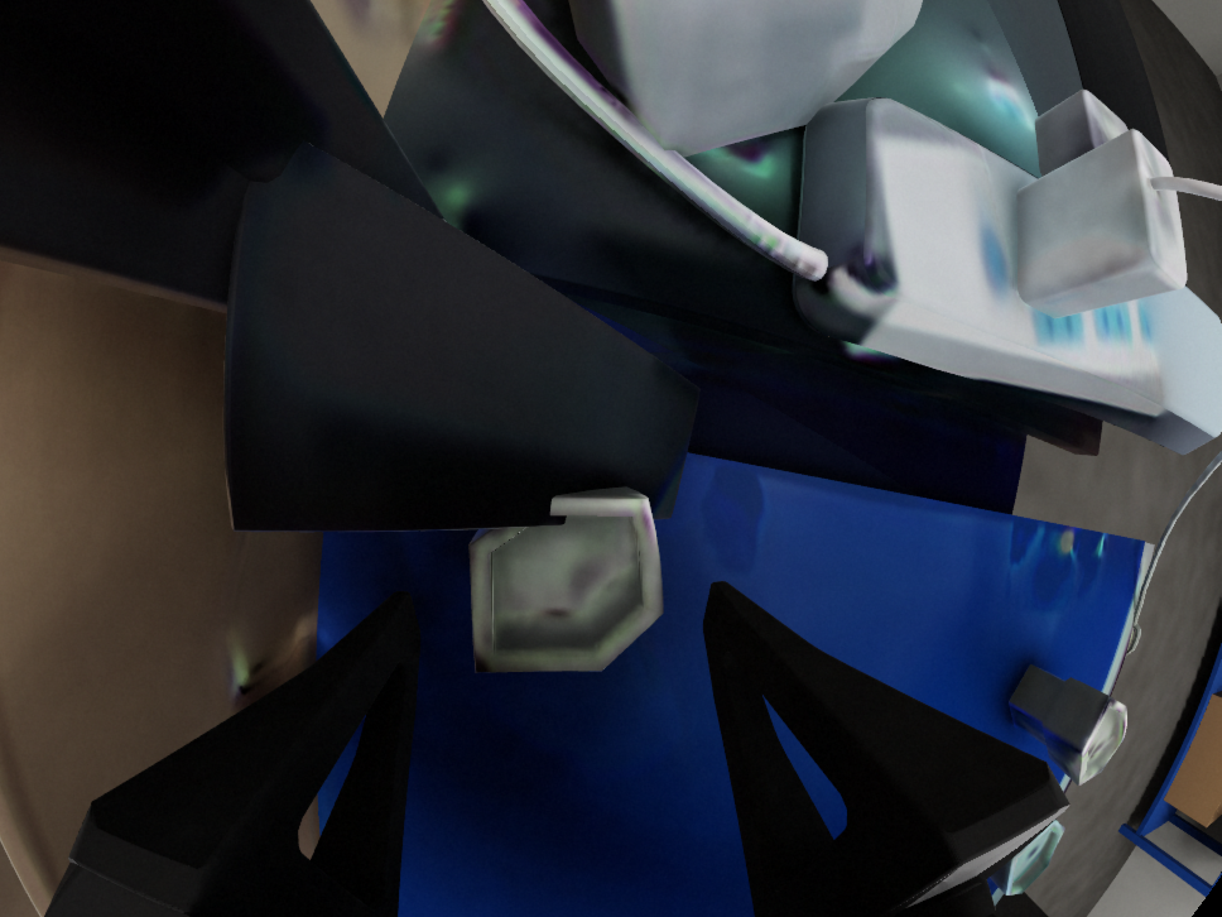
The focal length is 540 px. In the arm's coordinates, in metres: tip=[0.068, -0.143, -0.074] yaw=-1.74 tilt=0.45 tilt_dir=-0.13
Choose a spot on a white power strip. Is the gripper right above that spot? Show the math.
White power strip: pixel (929, 278)
Spot straight below the gripper: (561, 599)
Gap right in the picture ≈ 0.107 m
Gap up in the picture ≈ 0.079 m
Picture right, in the arm's axes = (cos(yaw), sin(yaw)) = (cos(-1.74), sin(-1.74)) = (-0.168, -0.986)
Picture up, in the arm's axes = (-sin(yaw), cos(yaw)) = (0.986, -0.168)
Move = gap right * picture right + gap up * picture up = 0.107 * (-0.168, -0.986) + 0.079 * (0.986, -0.168) = (0.060, -0.119) m
Goal = tip + move = (0.068, -0.143) + (0.060, -0.119) = (0.128, -0.262) m
Length of the move = sqrt(0.060^2 + (-0.119)^2) = 0.133 m
Lined up (within 0.02 m)? 0.133 >= 0.02, so no
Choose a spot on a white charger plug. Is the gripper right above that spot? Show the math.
White charger plug: pixel (1069, 258)
Spot straight below the gripper: (561, 599)
Gap right in the picture ≈ 0.150 m
Gap up in the picture ≈ 0.085 m
Picture right, in the arm's axes = (cos(yaw), sin(yaw)) = (cos(-1.74), sin(-1.74)) = (-0.168, -0.986)
Picture up, in the arm's axes = (-sin(yaw), cos(yaw)) = (0.986, -0.168)
Move = gap right * picture right + gap up * picture up = 0.150 * (-0.168, -0.986) + 0.085 * (0.986, -0.168) = (0.059, -0.162) m
Goal = tip + move = (0.068, -0.143) + (0.059, -0.162) = (0.127, -0.305) m
Length of the move = sqrt(0.059^2 + (-0.162)^2) = 0.172 m
Lined up (within 0.02 m)? 0.172 >= 0.02, so no
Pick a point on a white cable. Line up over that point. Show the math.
White cable: pixel (734, 212)
Spot straight below the gripper: (561, 599)
Gap right in the picture ≈ 0.052 m
Gap up in the picture ≈ 0.099 m
Picture right, in the arm's axes = (cos(yaw), sin(yaw)) = (cos(-1.74), sin(-1.74)) = (-0.168, -0.986)
Picture up, in the arm's axes = (-sin(yaw), cos(yaw)) = (0.986, -0.168)
Move = gap right * picture right + gap up * picture up = 0.052 * (-0.168, -0.986) + 0.099 * (0.986, -0.168) = (0.089, -0.068) m
Goal = tip + move = (0.068, -0.143) + (0.089, -0.068) = (0.157, -0.211) m
Length of the move = sqrt(0.089^2 + (-0.068)^2) = 0.112 m
Lined up before the move (within 0.02 m)? 0.112 >= 0.02, so no
